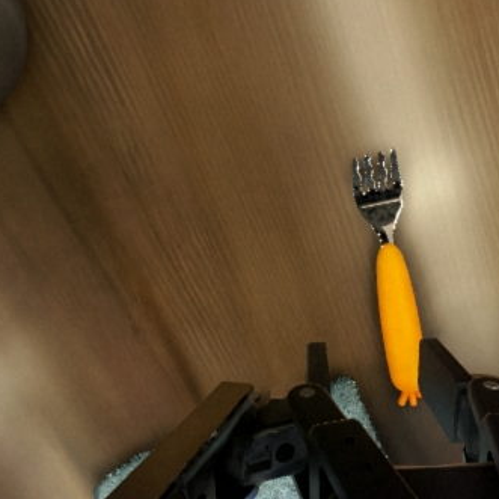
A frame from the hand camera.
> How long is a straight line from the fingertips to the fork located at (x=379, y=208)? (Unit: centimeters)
I estimate 10.0 cm.
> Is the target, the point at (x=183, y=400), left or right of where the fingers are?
The answer is left.
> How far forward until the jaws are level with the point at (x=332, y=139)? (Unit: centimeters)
The point at (x=332, y=139) is 8.7 cm ahead.
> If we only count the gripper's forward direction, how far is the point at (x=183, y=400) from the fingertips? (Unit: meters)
The point at (x=183, y=400): 0.086 m.
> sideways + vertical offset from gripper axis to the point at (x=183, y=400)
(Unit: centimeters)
The alignment correction needed for the point at (x=183, y=400) in the tool frame is 9.8 cm to the left and 6.5 cm down.
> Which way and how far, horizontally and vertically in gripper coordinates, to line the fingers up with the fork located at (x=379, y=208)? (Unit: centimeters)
Shift 1.7 cm to the right and 5.1 cm up.
